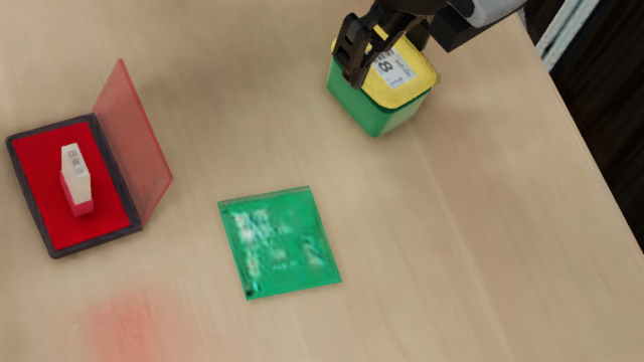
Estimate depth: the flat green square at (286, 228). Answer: 910 millimetres
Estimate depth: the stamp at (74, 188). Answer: 833 millimetres
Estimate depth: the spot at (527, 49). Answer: 1080 millimetres
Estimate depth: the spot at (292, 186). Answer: 941 millimetres
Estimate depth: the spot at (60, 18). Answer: 980 millimetres
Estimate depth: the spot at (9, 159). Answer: 897 millimetres
